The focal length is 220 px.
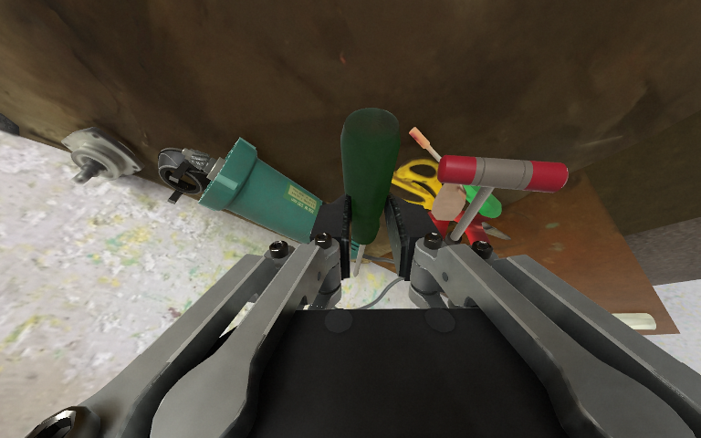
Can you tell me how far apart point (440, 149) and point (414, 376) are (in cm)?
23.4

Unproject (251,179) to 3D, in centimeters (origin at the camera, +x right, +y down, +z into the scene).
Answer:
(-10.2, -4.1, 22.8)

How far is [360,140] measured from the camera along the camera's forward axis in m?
0.080

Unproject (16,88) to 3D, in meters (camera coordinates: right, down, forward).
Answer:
(-0.342, -0.134, 0.228)

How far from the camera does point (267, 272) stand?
0.056 m

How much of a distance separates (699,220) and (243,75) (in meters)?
1.773

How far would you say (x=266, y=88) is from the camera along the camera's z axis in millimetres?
201

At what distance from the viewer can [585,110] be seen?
188 mm

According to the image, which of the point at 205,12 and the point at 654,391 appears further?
the point at 205,12

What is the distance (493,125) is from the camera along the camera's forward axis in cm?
20.6

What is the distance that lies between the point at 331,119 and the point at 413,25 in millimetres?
96

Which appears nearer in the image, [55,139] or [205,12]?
[205,12]

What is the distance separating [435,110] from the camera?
7.91 inches

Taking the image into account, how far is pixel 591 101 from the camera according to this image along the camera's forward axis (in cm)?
18.2

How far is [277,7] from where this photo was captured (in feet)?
0.514

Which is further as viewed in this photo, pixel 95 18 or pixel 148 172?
pixel 148 172

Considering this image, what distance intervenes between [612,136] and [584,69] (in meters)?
0.083
